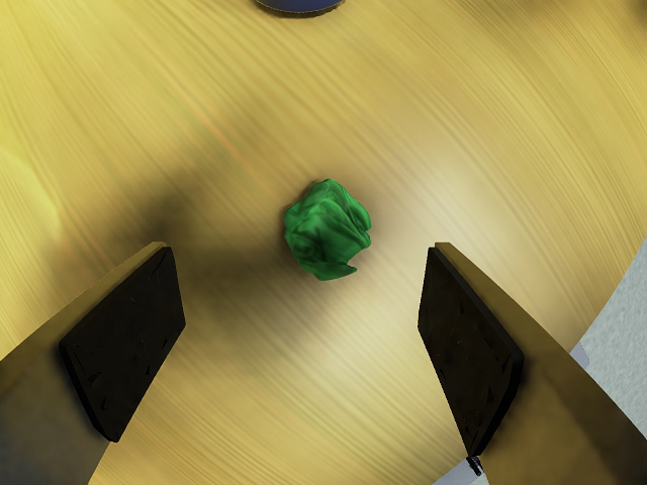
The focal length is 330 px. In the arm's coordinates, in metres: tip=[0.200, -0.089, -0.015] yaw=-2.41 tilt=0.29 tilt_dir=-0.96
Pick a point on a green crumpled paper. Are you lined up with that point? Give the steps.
Green crumpled paper: at (329, 220)
Going straight down, the gripper lands at: (303, 262)
Offset right in the image: about 0.011 m
Offset up in the image: about 0.018 m
Image right, in the arm's axes = (cos(yaw), sin(yaw)) = (cos(-2.41), sin(-2.41)) = (-0.744, -0.668)
Image up, in the arm's axes = (-sin(yaw), cos(yaw)) = (0.668, -0.744)
Move = offset right * image right + offset up * image up = 0.011 * (-0.744, -0.668) + 0.018 * (0.668, -0.744) = (0.004, -0.021) m
New position = tip + move = (0.200, -0.089) + (0.004, -0.021) = (0.204, -0.110) m
Distance to move = sqrt(0.004^2 + (-0.021)^2) = 0.021 m
Lined up (within 0.02 m)? 0.021 >= 0.02, so no
